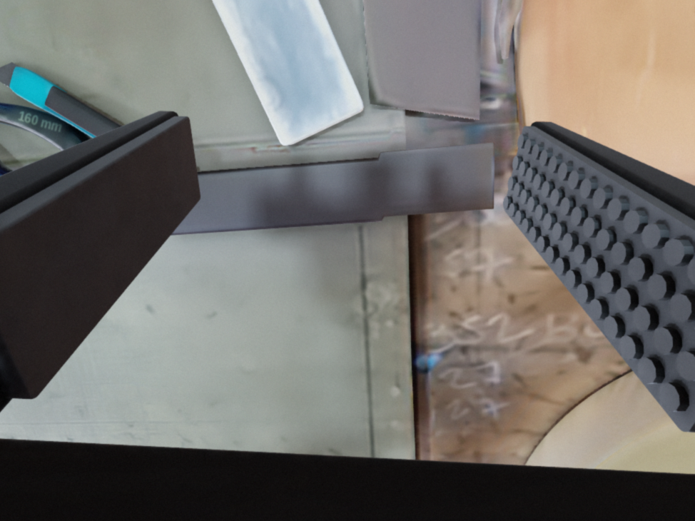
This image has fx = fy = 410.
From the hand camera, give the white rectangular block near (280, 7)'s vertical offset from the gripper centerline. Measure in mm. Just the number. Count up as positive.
36
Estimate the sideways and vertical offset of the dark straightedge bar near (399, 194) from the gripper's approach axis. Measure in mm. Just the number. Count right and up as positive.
36, -78
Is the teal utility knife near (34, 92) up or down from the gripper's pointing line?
down
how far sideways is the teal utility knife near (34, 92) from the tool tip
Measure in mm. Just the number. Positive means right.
-223
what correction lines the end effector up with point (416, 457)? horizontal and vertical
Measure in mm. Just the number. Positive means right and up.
70, -332
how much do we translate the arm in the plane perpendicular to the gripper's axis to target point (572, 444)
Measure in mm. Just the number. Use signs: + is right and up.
188, -275
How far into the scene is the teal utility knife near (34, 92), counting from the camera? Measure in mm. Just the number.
293
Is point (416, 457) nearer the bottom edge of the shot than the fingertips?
yes
